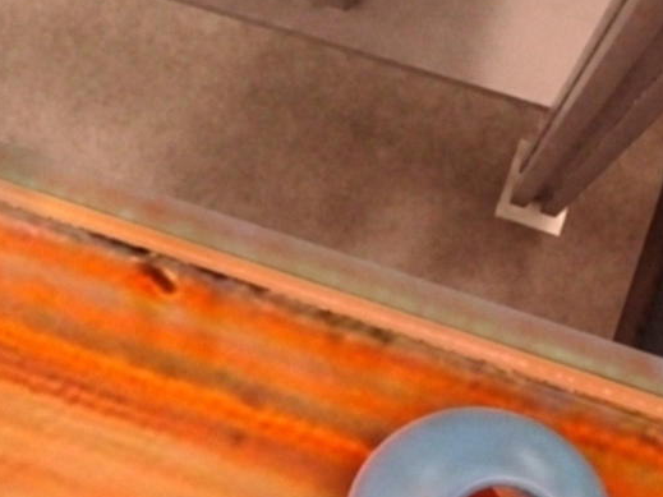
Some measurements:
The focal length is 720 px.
**Question:** What is the Euclidean distance between the spot at pixel (170, 367) and the spot at pixel (252, 387) in centimetres?
**Answer:** 1.0 centimeters

**Question:** How far does the spot at pixel (252, 387) lie from the point of view of this shot?
A. 13.8 centimeters B. 8.4 centimeters
**Answer:** B. 8.4 centimeters

**Question:** Quick sanity check: the spot at pixel (307, 378) more than 16 centimeters out from the camera?
A. No B. Yes
**Answer:** A. No

**Question:** How far off is the spot at pixel (170, 367) from whoever took this picture?
A. 3.9 centimeters B. 8.5 centimeters C. 12.5 centimeters D. 5.8 centimeters
**Answer:** B. 8.5 centimeters

**Question:** Which of the two, the spot at pixel (532, 422) or the spot at pixel (538, 211), is further from the camera?
A. the spot at pixel (538, 211) B. the spot at pixel (532, 422)
**Answer:** A. the spot at pixel (538, 211)

**Question:** what is distance of the spot at pixel (492, 442) to the camera
A. 2.8 centimeters B. 5.8 centimeters
**Answer:** B. 5.8 centimeters

